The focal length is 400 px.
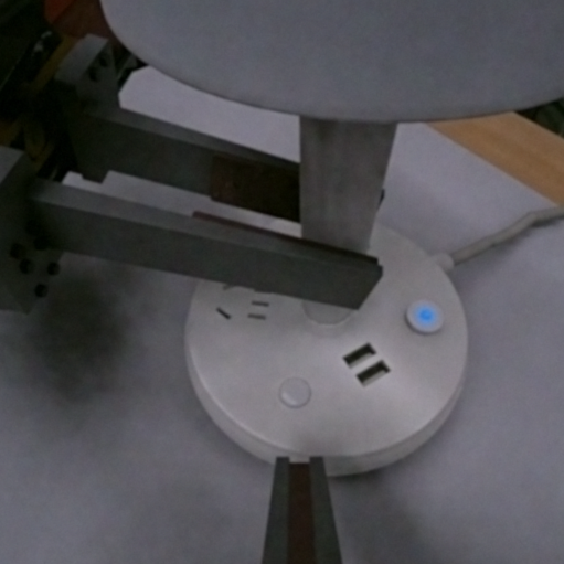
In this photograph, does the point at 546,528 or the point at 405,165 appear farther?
the point at 405,165

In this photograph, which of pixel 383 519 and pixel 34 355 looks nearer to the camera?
pixel 383 519

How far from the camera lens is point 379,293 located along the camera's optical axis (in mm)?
169

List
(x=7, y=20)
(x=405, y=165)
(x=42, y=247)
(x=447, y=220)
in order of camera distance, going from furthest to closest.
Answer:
(x=405, y=165) > (x=447, y=220) > (x=42, y=247) > (x=7, y=20)

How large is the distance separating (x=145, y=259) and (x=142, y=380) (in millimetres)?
83

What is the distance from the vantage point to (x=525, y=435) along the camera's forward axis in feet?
0.529

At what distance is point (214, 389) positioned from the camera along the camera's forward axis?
0.477ft

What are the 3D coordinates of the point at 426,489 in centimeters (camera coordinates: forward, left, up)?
(15.0, -5.7, -8.2)

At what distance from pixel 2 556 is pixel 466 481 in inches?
6.89

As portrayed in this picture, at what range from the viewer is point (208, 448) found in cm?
16.2

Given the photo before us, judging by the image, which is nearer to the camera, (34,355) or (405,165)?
(34,355)

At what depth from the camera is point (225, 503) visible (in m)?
0.149

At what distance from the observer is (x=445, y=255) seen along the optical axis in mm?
188

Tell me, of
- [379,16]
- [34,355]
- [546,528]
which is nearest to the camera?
[379,16]

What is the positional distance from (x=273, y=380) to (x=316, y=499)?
0.214ft

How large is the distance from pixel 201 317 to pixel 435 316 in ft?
0.308

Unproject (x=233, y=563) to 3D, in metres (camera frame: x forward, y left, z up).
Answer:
(0.137, 0.017, -0.101)

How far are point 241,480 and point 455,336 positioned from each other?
0.102m

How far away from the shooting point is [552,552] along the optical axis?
0.447 feet

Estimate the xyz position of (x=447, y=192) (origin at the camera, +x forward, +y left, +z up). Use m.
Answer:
(0.249, -0.102, 0.054)

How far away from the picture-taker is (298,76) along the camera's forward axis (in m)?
0.046

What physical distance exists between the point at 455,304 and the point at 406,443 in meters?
0.062

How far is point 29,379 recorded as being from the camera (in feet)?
0.597
